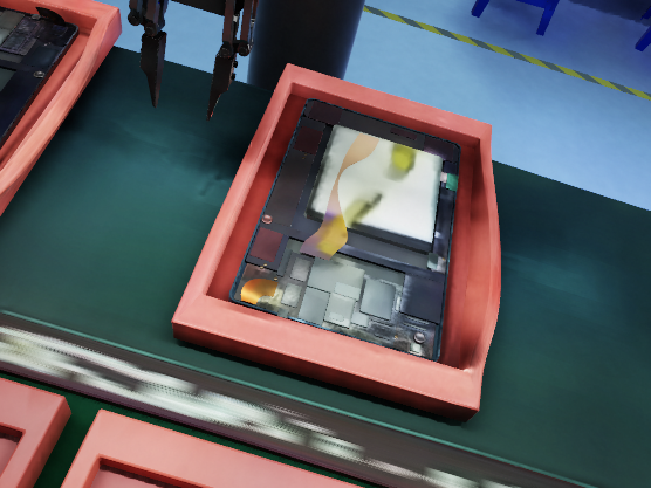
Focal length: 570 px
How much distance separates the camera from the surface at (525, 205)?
about 58.5 cm
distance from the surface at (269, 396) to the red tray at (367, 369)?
about 7.3 cm
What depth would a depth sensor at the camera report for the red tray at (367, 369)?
about 40.6 cm
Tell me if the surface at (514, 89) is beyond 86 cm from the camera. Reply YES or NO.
YES
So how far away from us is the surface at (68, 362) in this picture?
about 39.3 cm
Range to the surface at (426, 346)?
about 44.0 cm
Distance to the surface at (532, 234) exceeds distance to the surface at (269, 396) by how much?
about 15.4 cm
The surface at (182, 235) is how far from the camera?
about 47.8 cm
